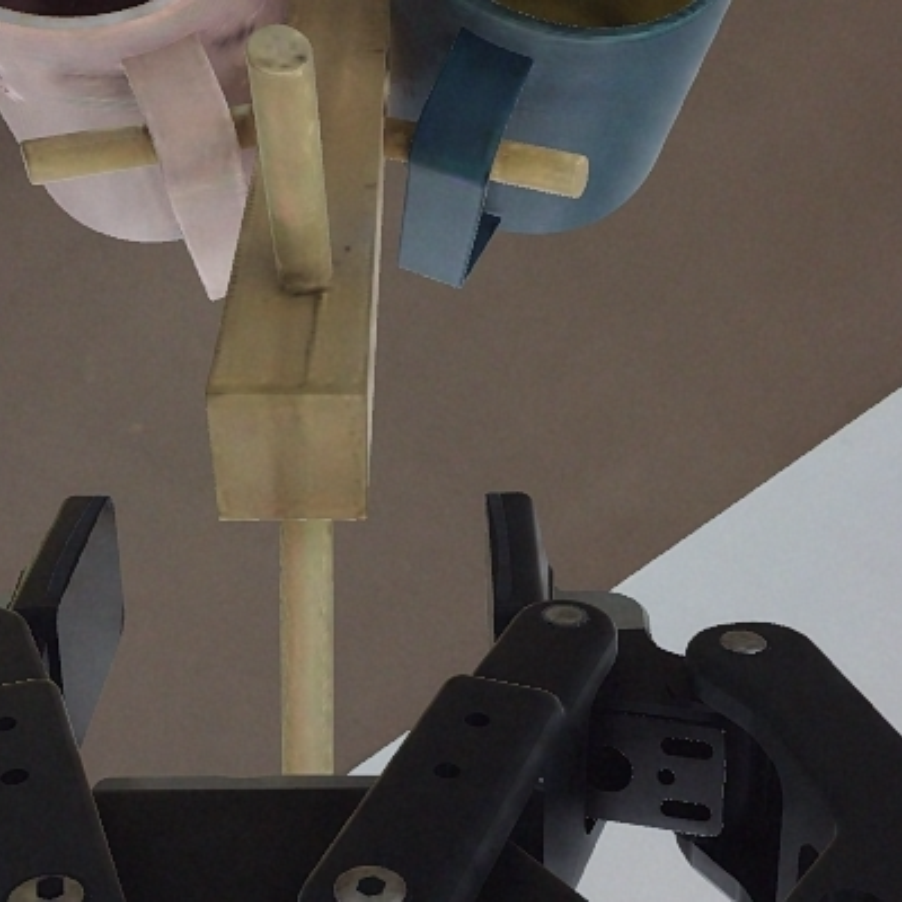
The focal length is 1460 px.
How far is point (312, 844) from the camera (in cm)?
13.2
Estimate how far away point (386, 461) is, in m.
0.65
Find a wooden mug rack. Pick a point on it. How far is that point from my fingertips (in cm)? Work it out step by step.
Where the fingertips would meet: at (306, 546), depth ≈ 21.5 cm
Wooden mug rack: at (312, 188), depth ≈ 22.6 cm
Forward = object depth − fingertip depth = 22.6 − 21.5 = 1.1 cm
Right of the fingertips ≈ 0.0 cm
Down from the fingertips ≈ -5.5 cm
Total distance = √(forward² + right² + down²) = √(1.1² + 0.0² + (-5.5)²) = 5.6 cm
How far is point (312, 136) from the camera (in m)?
0.22
